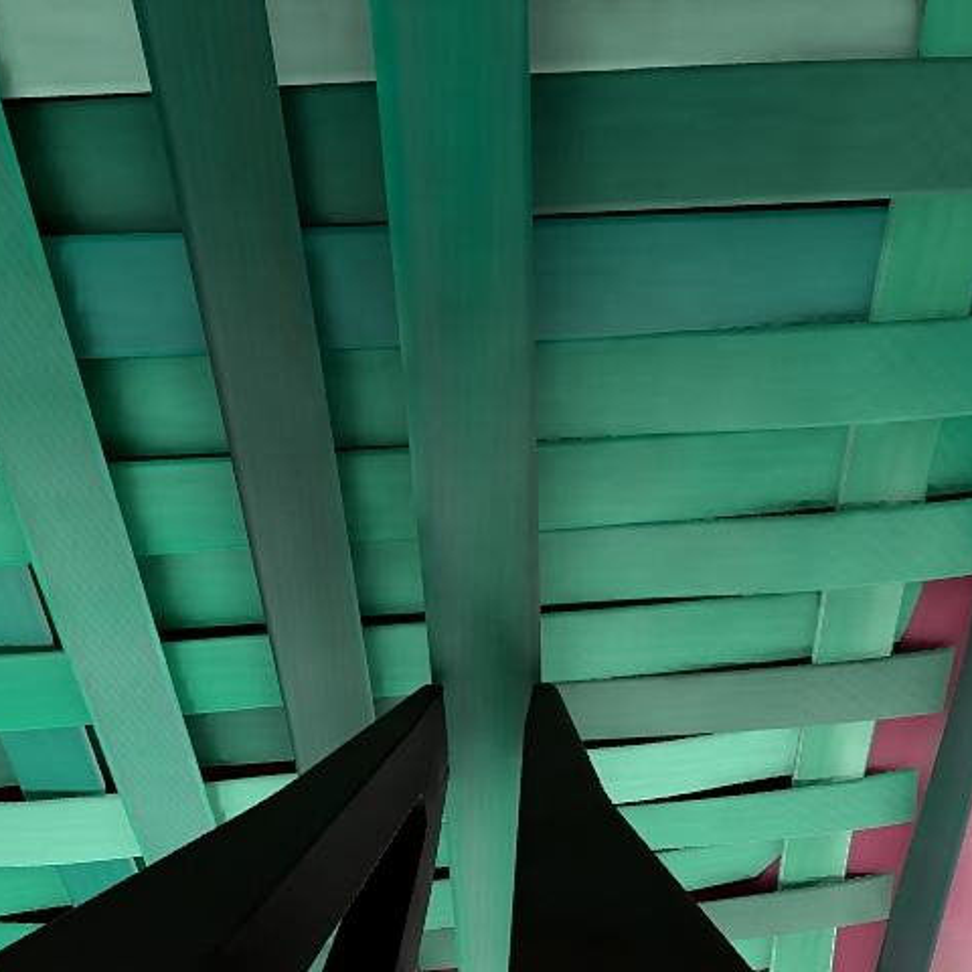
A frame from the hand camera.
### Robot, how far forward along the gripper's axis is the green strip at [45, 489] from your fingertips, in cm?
1.1 centimetres.

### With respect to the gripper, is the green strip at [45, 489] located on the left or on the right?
Left.

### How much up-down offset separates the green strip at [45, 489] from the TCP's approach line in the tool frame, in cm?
Up: 3.2 centimetres.

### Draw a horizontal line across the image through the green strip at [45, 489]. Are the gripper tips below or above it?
Below.

